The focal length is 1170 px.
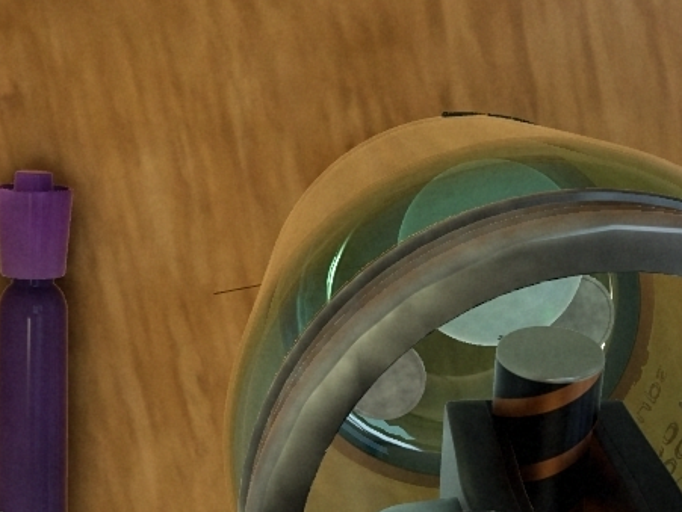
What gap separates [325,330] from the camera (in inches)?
5.57

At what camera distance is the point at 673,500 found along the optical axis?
134 millimetres

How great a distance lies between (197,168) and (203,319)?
3.9 cm

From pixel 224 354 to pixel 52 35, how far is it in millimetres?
90

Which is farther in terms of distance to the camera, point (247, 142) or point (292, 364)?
point (247, 142)

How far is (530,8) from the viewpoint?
0.289 m

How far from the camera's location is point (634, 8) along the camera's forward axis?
28.9cm

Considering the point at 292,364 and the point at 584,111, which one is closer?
the point at 292,364

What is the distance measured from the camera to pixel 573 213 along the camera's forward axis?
130mm

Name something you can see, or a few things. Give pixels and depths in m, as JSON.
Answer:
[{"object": "purple marker", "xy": [41, 471], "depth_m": 0.288}]

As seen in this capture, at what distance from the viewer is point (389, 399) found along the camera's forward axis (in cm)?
29.5

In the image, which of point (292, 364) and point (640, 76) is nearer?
point (292, 364)

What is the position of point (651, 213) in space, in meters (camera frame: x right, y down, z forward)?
(0.034, -0.005, 0.128)

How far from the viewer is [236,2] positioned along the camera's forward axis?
288 mm

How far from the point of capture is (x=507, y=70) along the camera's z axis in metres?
0.291

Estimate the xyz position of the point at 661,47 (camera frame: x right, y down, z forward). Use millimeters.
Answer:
(79, -52, 291)
